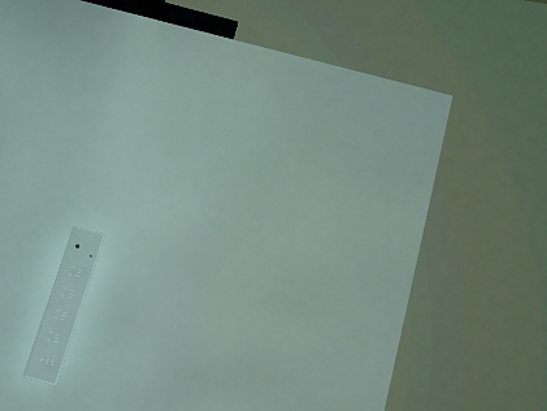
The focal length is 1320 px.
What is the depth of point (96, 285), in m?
2.35
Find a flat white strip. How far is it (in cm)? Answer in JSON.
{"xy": [66, 284], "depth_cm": 234.8}
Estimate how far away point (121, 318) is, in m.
2.34
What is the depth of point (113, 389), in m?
2.29
